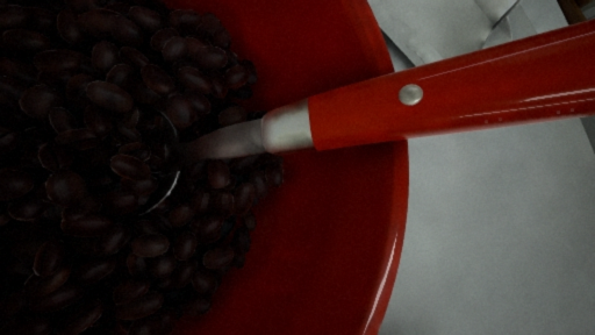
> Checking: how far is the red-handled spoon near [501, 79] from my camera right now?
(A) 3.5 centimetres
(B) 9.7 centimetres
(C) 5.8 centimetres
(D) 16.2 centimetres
(A) 3.5 centimetres
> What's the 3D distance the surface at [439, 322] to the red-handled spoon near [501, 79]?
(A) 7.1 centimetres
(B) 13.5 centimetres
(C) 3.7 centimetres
(B) 13.5 centimetres
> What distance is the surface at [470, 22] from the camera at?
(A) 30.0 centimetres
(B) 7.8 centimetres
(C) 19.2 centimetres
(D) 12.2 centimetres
(D) 12.2 centimetres
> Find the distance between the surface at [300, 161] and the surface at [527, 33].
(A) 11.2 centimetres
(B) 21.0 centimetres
(B) 21.0 centimetres
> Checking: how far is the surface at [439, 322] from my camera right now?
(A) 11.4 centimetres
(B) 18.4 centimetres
(A) 11.4 centimetres
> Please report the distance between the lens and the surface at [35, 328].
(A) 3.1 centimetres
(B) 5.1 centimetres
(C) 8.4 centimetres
(B) 5.1 centimetres
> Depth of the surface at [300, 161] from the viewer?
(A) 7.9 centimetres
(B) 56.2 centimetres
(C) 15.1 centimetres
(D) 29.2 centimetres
(A) 7.9 centimetres
